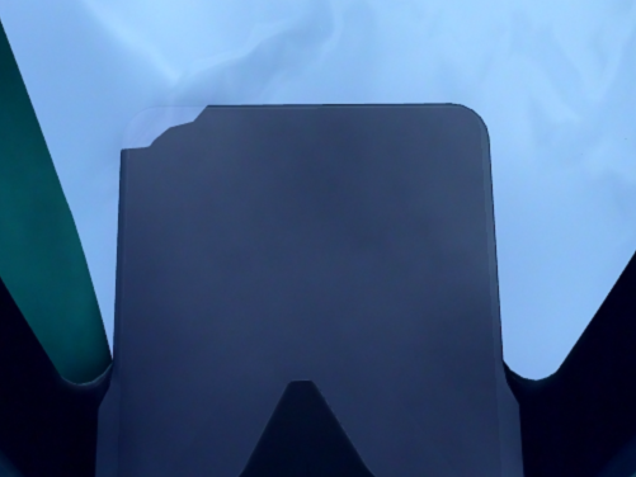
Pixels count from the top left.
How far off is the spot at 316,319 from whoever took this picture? 22.0 cm
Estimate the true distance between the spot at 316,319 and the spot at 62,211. 9.9 cm
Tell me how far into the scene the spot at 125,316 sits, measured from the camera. 21.8 cm
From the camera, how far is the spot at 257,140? 23.2 cm
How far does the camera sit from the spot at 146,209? 22.6 cm
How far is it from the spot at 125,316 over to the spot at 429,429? 10.5 cm
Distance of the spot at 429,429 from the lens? 21.4 cm
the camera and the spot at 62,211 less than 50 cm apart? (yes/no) yes
